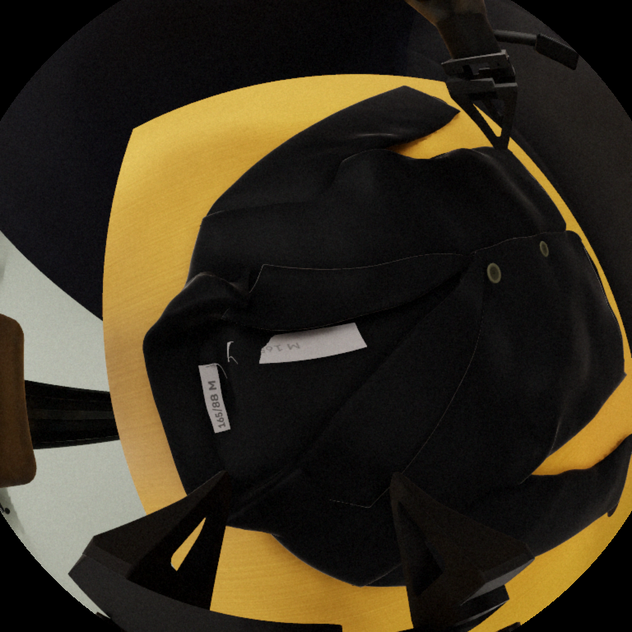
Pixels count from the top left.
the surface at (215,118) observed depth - 33.2cm
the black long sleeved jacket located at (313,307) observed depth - 20.1cm
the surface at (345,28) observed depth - 45.6cm
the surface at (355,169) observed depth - 24.7cm
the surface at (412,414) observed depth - 18.4cm
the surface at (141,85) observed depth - 37.4cm
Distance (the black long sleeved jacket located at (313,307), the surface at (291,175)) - 16.0cm
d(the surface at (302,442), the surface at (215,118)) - 50.0cm
